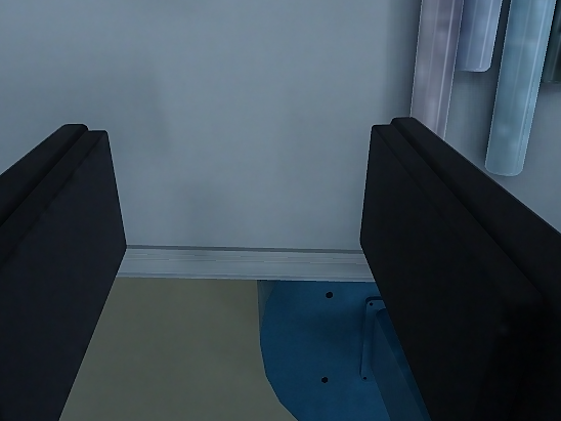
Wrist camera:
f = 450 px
The pale pink pen at pixel (x=438, y=12) appears at a camera distance of 4 inches.
Between the point at (x=391, y=149) and the light blue pen at pixel (x=510, y=135), the lens is nearest to the point at (x=391, y=149).
In this image, the depth of the point at (x=176, y=122) is roughly 5 inches.
Along the camera's viewing axis, the point at (x=229, y=235) is 5 inches out.
The point at (x=247, y=160) has a depth from the camera of 5 inches.
As far as I can tell, the point at (x=446, y=82) is 4 inches from the camera.
Seen from the camera, the point at (x=279, y=241) lies at a depth of 5 inches.
